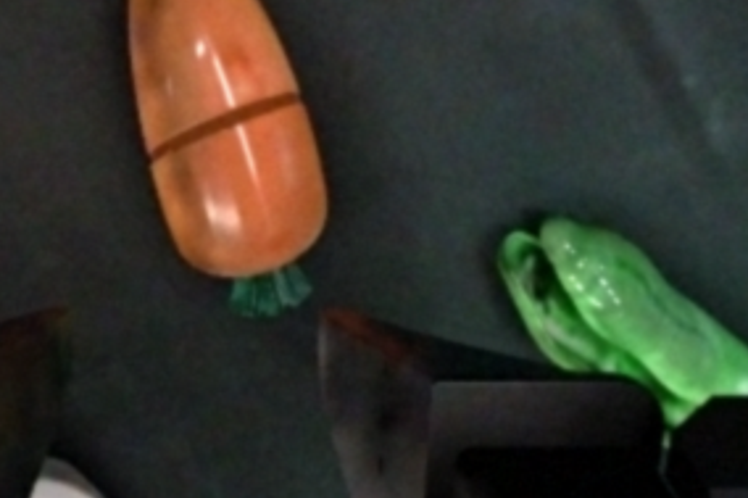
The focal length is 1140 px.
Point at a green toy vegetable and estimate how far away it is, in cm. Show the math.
Position in the image: (657, 322)
Edge pixels: (626, 350), (677, 292)
Size in the image = √((677 - 626)² + (350 - 292)²) = 77 px
Real size ≈ 1.9 cm
Depth = focal length × real size / size in the image = 1140 × 1.9 / 77 = 28.1 cm
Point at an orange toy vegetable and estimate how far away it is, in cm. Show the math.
Position in the image: (238, 164)
Edge pixels: (174, 238), (323, 188)
Size in the image = √((323 - 174)² + (238 - 188)²) = 157 px
Real size ≈ 3.3 cm
Depth = focal length × real size / size in the image = 1140 × 3.3 / 157 = 24.0 cm
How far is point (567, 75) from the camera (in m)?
0.254
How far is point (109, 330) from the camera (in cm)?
27.5
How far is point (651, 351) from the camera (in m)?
0.261
